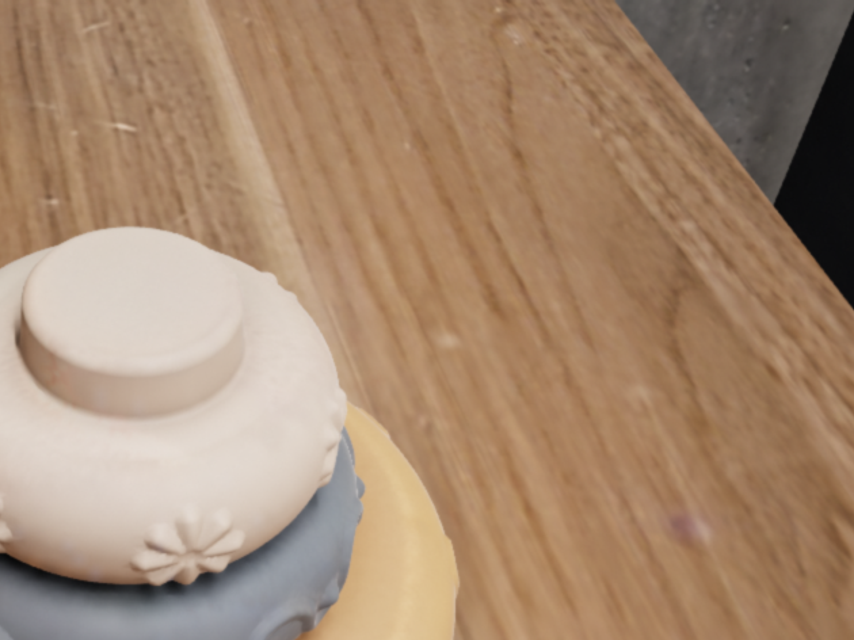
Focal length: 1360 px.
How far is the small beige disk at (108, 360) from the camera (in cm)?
16.2
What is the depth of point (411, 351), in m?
0.251
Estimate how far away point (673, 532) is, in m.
0.227
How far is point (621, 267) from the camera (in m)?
0.276
